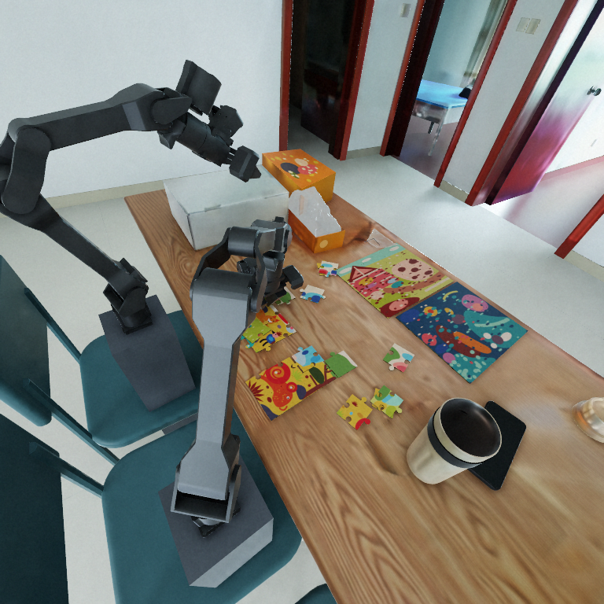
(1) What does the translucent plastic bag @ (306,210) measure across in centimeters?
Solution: 10.1 centimetres
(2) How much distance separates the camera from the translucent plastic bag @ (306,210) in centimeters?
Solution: 99.0 centimetres
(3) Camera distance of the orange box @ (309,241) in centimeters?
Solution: 98.7 centimetres
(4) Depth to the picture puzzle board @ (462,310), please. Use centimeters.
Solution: 85.6 centimetres
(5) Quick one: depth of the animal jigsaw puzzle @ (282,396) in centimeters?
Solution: 63.5 centimetres
